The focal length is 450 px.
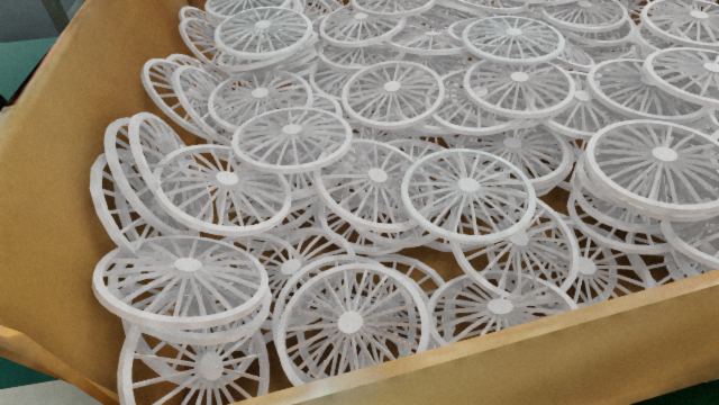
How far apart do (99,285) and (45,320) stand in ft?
0.05

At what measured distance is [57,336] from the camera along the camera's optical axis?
118 millimetres

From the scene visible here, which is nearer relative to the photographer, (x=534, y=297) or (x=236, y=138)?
(x=534, y=297)

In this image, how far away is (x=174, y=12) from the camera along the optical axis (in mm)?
282

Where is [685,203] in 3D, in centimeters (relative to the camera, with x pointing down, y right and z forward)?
(0.0, 12.3, 16.9)

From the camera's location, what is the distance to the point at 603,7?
10.88 inches

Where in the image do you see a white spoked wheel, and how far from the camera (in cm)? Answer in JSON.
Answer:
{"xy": [389, 35], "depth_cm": 24.6}

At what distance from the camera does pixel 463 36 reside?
236 millimetres

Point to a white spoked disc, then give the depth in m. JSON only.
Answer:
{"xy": [396, 87], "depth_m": 0.221}

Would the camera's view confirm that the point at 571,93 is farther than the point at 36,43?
No

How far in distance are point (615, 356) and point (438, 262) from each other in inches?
3.30

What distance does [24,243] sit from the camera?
119mm

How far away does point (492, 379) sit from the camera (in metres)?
0.10

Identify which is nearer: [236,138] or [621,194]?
[621,194]

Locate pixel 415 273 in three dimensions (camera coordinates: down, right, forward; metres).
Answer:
(0.030, 0.023, 0.185)

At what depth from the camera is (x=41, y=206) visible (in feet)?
0.42

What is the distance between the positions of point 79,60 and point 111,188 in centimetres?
4.9

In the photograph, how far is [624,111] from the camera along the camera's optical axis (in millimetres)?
193

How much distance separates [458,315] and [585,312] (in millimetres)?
81
